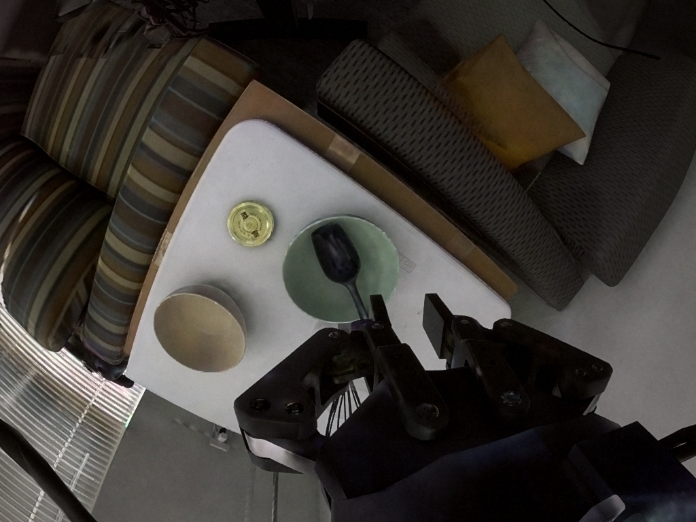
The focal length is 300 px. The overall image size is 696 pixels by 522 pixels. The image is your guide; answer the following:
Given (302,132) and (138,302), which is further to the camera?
(138,302)

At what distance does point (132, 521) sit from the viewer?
458 millimetres

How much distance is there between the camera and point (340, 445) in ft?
0.220

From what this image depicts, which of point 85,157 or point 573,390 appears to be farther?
point 85,157

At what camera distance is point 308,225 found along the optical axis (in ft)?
1.124

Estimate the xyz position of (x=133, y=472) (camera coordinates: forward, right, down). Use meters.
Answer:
(0.591, -0.646, 0.635)

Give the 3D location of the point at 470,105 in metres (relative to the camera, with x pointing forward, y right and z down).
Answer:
(0.503, 0.239, -0.302)

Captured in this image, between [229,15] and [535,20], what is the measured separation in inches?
38.16

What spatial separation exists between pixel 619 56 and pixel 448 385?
3.547 feet

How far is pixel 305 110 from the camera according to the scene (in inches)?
37.47

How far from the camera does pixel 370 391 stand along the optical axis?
11.6 cm

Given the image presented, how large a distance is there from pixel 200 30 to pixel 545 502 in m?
0.761

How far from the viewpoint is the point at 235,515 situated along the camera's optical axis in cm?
68.9

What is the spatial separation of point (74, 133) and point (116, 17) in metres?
0.311

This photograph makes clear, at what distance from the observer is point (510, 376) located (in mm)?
79

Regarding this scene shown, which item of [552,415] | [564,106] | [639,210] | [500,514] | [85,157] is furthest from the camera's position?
[85,157]

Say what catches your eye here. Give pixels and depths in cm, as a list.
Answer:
- black spoon (328, 249): 41.8 cm
- round yellow disc (256, 222): 40.0 cm
- beige bowl (204, 332): 46.7 cm

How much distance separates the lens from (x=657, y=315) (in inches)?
15.38
